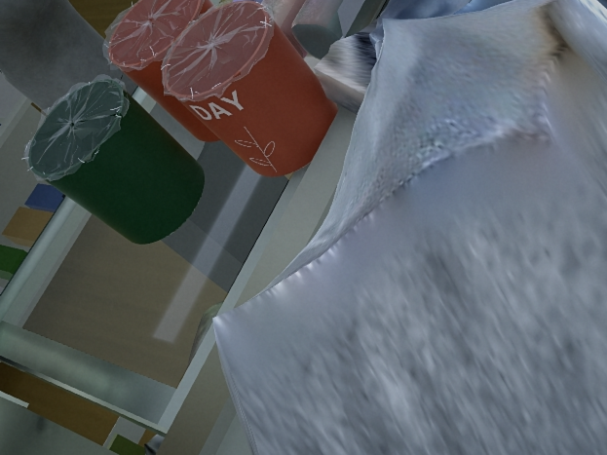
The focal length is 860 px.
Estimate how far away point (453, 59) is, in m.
0.354
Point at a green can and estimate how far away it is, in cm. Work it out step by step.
Position in the image: (123, 152)
Opposite edges: (53, 103), (173, 231)
Size in the image = √((173 - 53)² + (231 - 103)²) = 175 px
True size ≈ 11.5 cm
Distance = focal length × true size / size in the image = 860 × 11.5 / 175 = 56.5 cm
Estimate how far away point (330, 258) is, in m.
0.323
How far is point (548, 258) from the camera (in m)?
0.265
